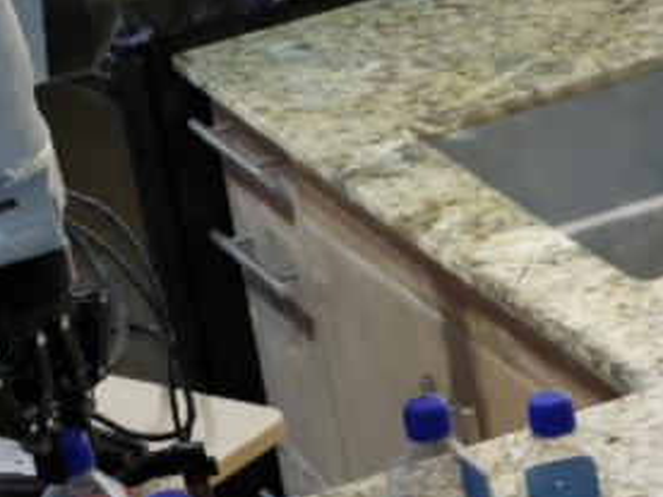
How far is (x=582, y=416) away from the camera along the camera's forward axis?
3.060 metres

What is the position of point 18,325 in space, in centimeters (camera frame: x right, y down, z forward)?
(-20.1, 4.9, 259.7)

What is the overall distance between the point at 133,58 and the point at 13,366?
148.4cm

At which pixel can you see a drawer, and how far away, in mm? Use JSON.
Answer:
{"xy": [277, 291], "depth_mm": 3932}

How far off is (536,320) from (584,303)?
0.135ft

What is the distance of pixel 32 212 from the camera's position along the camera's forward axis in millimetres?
2522

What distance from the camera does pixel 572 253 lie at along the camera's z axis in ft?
11.069

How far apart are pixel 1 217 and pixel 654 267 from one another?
1304 millimetres

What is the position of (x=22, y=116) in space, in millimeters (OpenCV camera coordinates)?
(-195, -83, 2545)

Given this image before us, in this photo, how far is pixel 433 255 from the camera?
3.458m

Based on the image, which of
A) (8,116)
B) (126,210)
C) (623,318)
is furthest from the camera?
(126,210)

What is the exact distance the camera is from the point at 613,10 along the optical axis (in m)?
3.953

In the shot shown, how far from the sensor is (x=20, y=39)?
2.540 metres

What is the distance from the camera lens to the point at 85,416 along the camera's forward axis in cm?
265.7

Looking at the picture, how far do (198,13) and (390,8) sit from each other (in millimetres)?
194

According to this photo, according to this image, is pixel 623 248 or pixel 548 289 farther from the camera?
pixel 623 248

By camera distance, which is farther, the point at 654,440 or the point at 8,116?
the point at 654,440

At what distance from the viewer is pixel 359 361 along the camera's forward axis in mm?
3853
